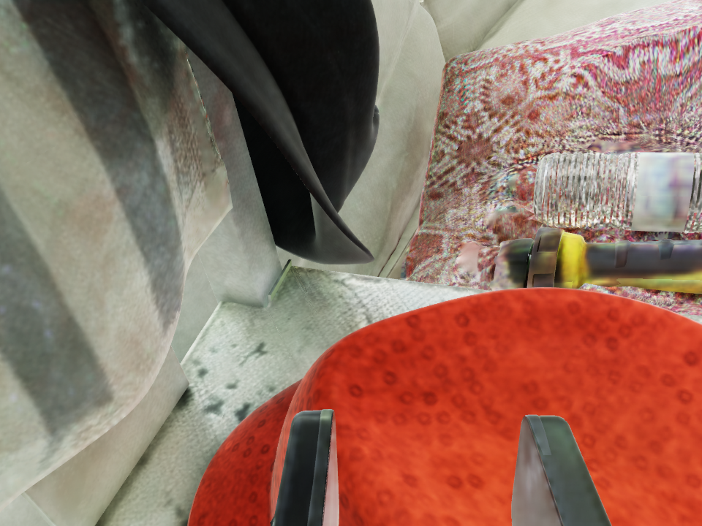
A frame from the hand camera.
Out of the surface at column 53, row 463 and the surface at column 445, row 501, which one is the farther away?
My answer is the surface at column 53, row 463.
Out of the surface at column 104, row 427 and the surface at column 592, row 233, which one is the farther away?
My answer is the surface at column 592, row 233.
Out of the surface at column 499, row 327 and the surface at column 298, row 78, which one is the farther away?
My answer is the surface at column 298, row 78.
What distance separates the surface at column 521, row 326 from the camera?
The camera is 0.202 metres from the surface at column 521, row 326.
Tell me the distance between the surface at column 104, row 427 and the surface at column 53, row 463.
~0.017 metres
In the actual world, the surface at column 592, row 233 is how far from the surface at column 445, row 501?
It comes to 0.444 metres.
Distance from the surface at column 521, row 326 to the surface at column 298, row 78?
Estimated: 0.120 metres.
